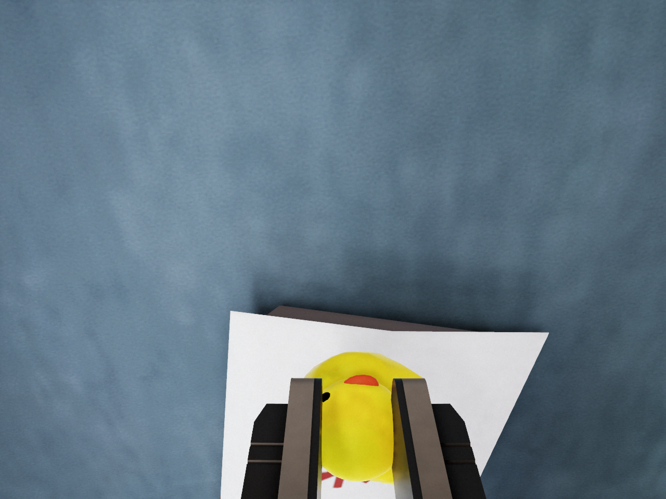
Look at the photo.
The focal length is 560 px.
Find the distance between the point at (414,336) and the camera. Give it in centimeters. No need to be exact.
The camera is 19 cm from the point at (414,336).

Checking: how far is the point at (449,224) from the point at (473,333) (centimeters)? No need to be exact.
About 4 cm apart.

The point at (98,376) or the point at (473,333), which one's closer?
Going with the point at (473,333).

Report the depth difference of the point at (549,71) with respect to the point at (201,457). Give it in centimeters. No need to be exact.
I'd say -9 cm.

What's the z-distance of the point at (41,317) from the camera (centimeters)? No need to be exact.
22 cm or so.

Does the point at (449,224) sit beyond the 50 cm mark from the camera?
No

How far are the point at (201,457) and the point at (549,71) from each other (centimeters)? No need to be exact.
It comes to 21 cm.

